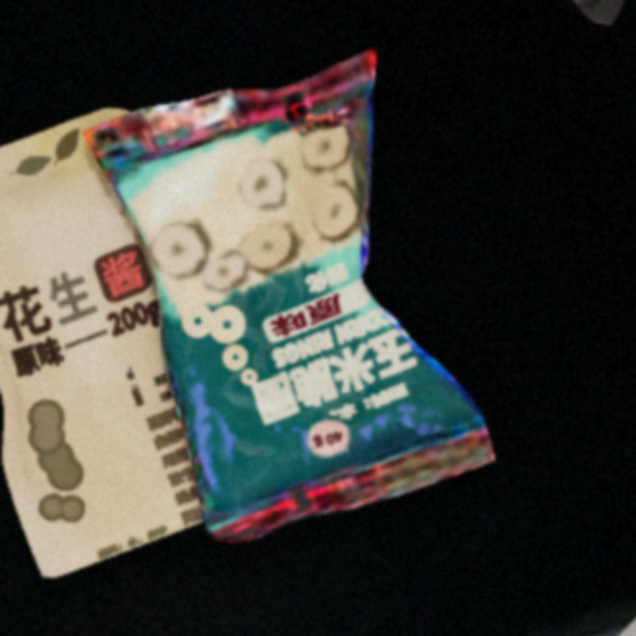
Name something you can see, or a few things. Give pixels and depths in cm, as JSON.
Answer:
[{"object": "snack bag", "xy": [223, 244], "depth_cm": 166.8}]

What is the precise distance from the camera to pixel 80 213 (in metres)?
1.698

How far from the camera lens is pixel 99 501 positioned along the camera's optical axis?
1.668 metres

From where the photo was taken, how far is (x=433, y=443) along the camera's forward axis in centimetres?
167.8

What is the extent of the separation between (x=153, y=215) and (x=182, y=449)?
0.100m

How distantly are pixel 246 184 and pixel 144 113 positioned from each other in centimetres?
5.9

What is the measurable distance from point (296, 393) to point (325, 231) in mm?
72

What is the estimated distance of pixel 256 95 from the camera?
171.1 cm

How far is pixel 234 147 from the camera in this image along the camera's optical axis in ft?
5.558

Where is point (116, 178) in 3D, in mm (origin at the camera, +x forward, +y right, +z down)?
(1692, -86, -60)

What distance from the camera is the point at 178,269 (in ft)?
5.482

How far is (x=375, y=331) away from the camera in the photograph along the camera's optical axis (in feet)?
5.489

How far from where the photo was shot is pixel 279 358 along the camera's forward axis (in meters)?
1.659

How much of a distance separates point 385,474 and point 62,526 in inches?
5.43

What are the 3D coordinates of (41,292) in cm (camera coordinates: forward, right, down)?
(168.2, -11.7, -1.1)
